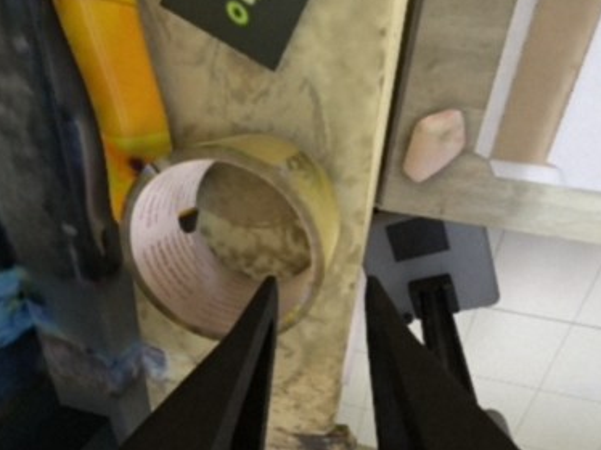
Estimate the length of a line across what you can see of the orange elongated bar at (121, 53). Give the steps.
Actual size ≈ 2.8 cm
Endpoints: (78, 66), (146, 47)
Apparent size = √((146 − 78)² + (66 − 47)²) = 71 px
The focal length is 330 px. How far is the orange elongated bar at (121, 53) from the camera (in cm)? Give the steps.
Depth = focal length × actual size ÷ apparent size = 330 × 2.8 ÷ 71 = 13.0 cm
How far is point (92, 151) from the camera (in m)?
0.165
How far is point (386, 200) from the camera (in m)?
0.548
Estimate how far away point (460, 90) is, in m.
0.467
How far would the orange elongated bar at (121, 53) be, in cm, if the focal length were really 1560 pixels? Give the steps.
Depth = focal length × actual size ÷ apparent size = 1560 × 2.8 ÷ 71 = 61.5 cm
